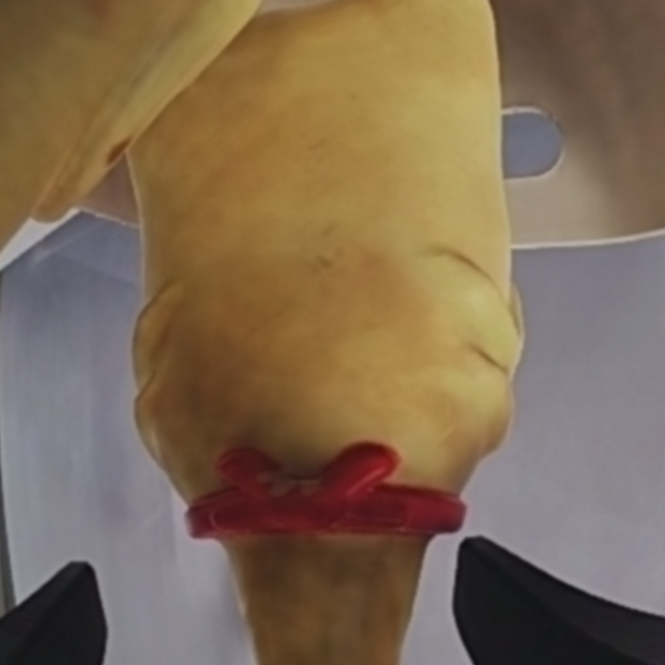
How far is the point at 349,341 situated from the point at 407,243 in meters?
0.02

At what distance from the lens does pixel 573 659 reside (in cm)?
6.7

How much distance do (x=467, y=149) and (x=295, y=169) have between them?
0.03 metres

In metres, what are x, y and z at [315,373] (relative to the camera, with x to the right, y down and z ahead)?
(-0.002, 0.006, 0.080)

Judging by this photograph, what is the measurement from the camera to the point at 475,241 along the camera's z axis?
0.302ft

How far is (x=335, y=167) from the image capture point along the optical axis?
0.299ft

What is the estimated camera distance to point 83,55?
54 millimetres

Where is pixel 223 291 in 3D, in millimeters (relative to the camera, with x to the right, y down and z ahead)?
(-18, -7, 89)

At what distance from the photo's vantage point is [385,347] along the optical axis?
0.266 feet

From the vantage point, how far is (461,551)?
114 millimetres

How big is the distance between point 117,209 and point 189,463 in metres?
0.11

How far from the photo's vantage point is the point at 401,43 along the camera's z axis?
0.310 ft

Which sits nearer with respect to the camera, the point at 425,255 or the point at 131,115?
the point at 131,115

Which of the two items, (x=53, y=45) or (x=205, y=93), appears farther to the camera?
(x=205, y=93)

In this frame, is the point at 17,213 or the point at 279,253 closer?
the point at 17,213

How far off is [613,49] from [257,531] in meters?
0.19

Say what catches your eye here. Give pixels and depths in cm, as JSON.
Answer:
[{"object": "yellow rubber chicken", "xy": [369, 157], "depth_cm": 9.1}]

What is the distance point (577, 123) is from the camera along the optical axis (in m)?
0.18
